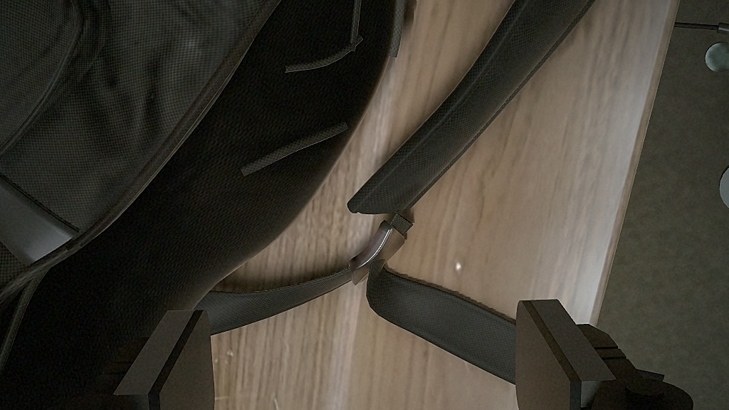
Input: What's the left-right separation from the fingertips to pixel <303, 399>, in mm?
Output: Left: 29 millimeters.
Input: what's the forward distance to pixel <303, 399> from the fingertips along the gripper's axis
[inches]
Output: 10.0 inches.
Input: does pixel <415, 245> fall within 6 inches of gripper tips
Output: No.
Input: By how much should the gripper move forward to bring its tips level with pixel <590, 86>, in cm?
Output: 20.0 centimeters.
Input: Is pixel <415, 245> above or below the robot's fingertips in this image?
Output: Above.
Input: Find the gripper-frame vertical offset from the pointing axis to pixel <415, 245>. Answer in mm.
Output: Down: 45 millimeters.
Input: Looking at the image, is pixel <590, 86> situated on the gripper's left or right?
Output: Right.
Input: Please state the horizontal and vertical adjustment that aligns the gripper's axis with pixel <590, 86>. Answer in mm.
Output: Right: 95 millimeters, up: 32 millimeters.
